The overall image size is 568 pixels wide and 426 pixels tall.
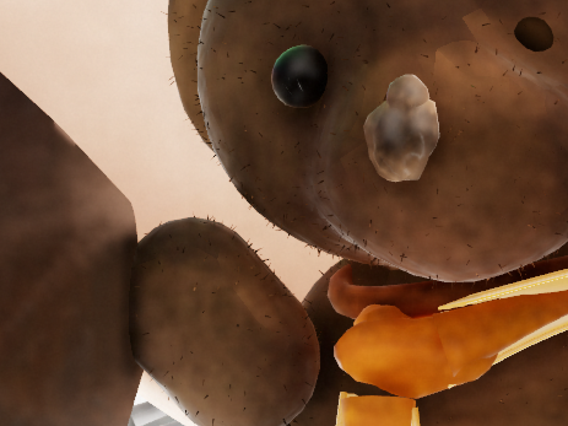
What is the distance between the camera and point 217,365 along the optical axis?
78 mm

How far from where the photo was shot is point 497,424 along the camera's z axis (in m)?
0.081

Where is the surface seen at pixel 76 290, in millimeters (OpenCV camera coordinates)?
(-11, 4, 67)

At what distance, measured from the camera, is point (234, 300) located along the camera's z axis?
0.078 m

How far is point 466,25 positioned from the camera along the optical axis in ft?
0.233

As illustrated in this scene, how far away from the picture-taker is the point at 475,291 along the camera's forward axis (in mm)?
77

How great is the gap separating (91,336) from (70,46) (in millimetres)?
91

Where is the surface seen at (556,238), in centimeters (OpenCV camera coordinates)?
(1.6, 0.2, 7.1)

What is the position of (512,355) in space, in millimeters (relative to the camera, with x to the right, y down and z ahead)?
(15, 9, 81)

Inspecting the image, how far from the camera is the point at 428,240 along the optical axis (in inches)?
2.73

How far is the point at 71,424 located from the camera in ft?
0.221

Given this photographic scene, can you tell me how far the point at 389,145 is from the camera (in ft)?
0.216

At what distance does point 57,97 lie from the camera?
0.499 ft

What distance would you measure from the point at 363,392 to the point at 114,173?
3.05 inches
